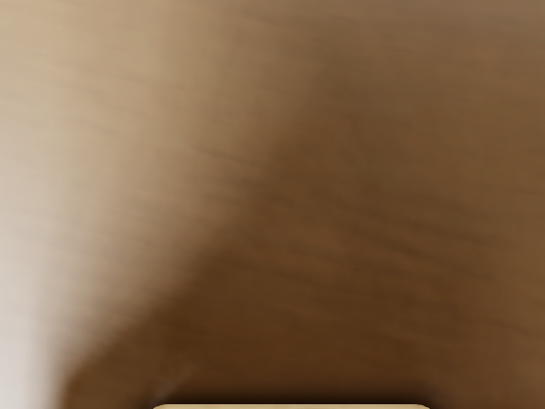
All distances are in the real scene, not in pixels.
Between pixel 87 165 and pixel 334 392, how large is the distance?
0.033 metres

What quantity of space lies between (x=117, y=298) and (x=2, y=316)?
0.038ft

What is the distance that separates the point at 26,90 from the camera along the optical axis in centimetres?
10.7

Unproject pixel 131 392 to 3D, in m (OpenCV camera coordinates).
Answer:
(-0.014, 0.019, 0.109)

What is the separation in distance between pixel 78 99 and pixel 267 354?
31mm

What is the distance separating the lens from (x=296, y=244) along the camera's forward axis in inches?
4.24

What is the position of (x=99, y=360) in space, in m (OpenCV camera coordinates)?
(-0.017, 0.016, 0.109)

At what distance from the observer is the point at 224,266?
10.8cm

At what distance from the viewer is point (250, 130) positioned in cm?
10.7

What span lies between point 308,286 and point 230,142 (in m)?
0.016

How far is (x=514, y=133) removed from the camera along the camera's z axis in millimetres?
106

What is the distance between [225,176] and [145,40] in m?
0.015

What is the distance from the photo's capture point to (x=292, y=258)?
0.108 meters

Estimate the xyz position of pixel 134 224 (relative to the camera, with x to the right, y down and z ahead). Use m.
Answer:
(-0.014, 0.002, 0.108)

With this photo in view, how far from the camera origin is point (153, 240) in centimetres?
10.8

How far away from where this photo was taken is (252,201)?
4.23 inches

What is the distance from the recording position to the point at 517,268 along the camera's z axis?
10.7cm
